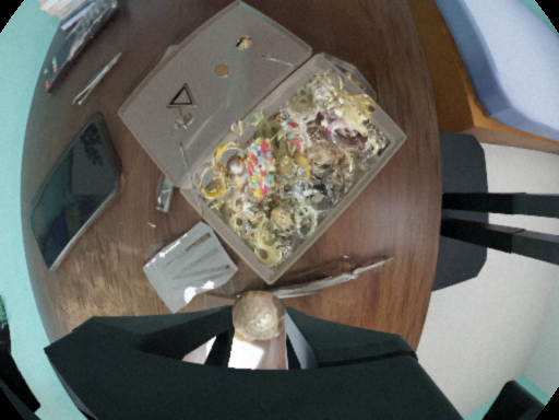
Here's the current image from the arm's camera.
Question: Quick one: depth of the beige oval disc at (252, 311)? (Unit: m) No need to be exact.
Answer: 0.10 m

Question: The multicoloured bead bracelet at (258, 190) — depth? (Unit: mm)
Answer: 131 mm

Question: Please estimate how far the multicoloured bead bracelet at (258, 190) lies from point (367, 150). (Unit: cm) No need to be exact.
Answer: 8 cm

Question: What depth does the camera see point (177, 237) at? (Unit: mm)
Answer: 163 mm

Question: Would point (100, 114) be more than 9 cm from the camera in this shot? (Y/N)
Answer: Y

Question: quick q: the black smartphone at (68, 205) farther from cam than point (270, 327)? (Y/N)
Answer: Y

